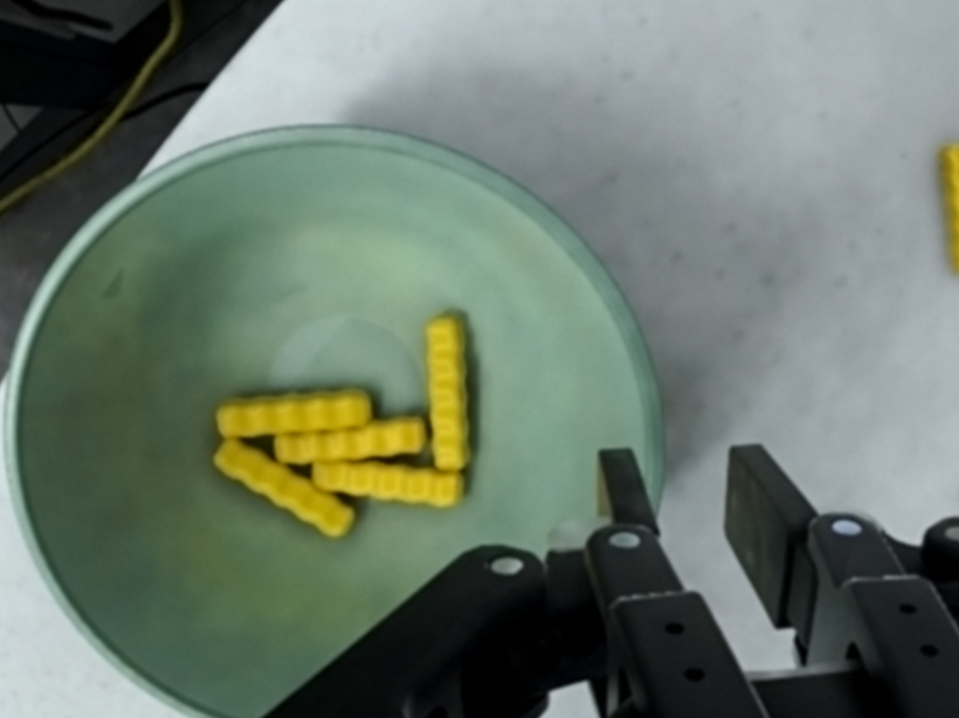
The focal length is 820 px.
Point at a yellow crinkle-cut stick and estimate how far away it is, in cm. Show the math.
Position in the image: (325, 507)
Edge pixels: (220, 448), (349, 525)
Span in pixels = √((349 − 220)² + (525 − 448)²) = 150 px
Actual span ≈ 4.9 cm
Distance = focal length × actual span ÷ span in pixels = 820 × 4.9 ÷ 150 = 26.8 cm
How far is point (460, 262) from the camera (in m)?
0.238
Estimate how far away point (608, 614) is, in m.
0.104
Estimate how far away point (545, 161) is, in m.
0.256
